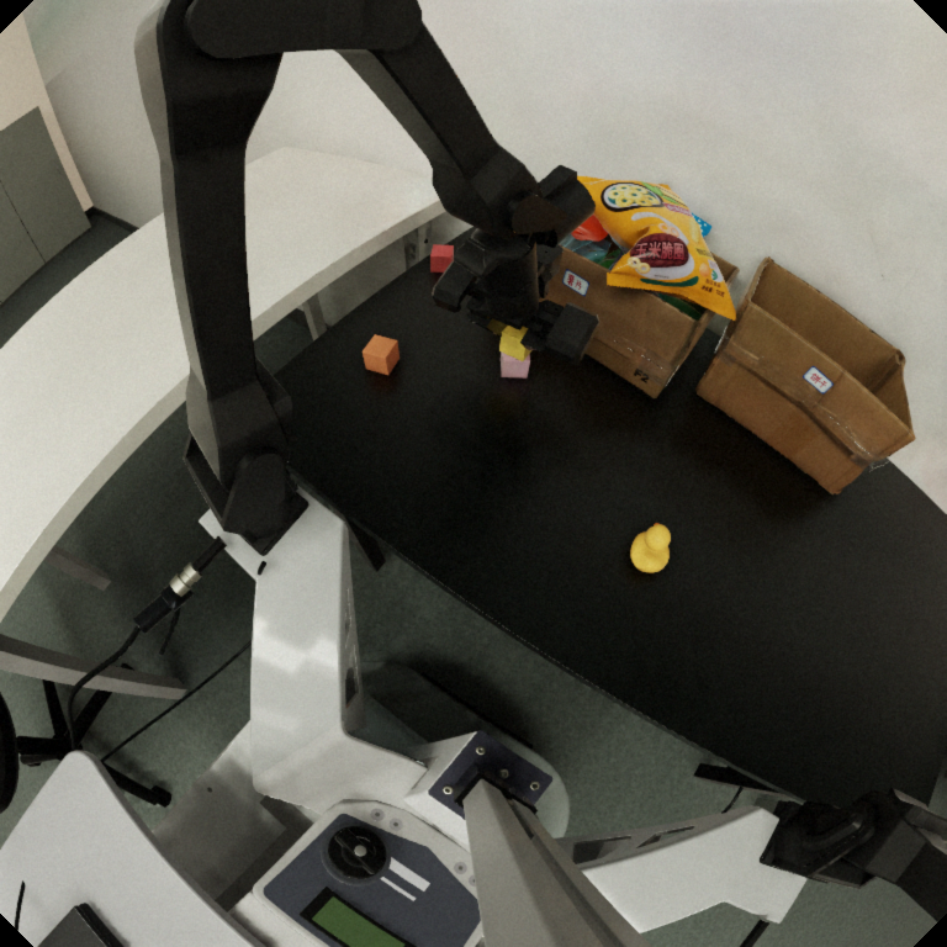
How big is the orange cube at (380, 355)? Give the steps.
True span ≈ 4.7 cm
Endpoints: (376, 372), (385, 338)
Span in the image = √((385 - 376)² + (372 - 338)²) = 35 px
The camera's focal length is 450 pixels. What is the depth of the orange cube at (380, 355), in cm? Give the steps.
Depth = focal length × true span / span in the image = 450 × 4.7 / 35 = 60.4 cm
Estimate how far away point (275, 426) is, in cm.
27.1
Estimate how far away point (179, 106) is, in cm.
10.1
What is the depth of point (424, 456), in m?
0.520
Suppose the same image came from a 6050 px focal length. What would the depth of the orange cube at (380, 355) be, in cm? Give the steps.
Depth = focal length × true span / span in the image = 6050 × 4.7 / 35 = 812.4 cm
